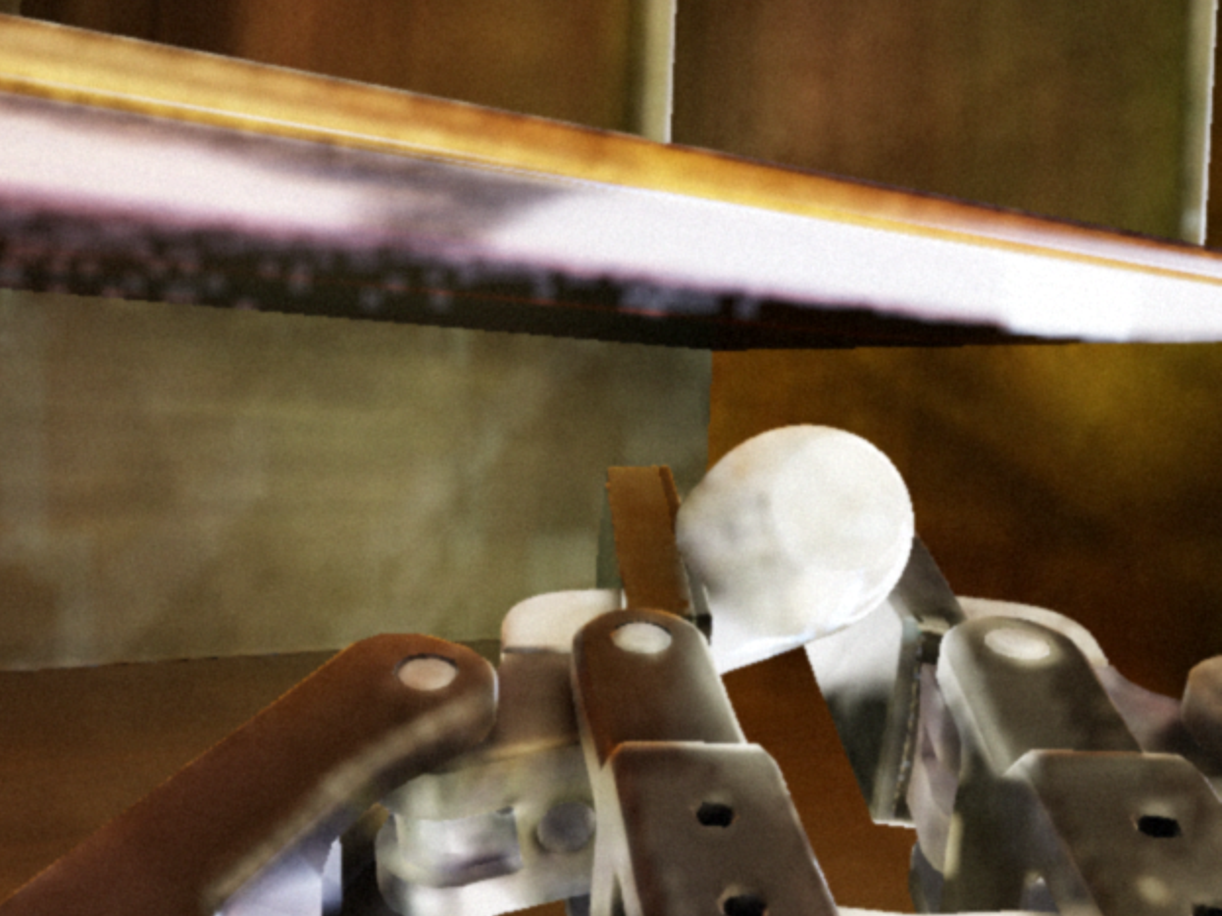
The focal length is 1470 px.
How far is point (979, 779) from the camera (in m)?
0.11
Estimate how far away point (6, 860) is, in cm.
22.6
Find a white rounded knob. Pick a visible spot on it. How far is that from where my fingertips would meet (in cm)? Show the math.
Where the fingertips would meet: at (732, 553), depth ≈ 17.0 cm
White rounded knob: at (791, 571), depth ≈ 12.4 cm
Forward = object depth - fingertip depth = 12.4 - 17.0 = -4.6 cm
Right of the fingertips ≈ -0.3 cm
Down from the fingertips ≈ -0.2 cm
Total distance = √(forward² + right² + down²) = √((-4.6)² + (-0.3)² + (-0.2)²) = 4.6 cm
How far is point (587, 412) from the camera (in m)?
0.48
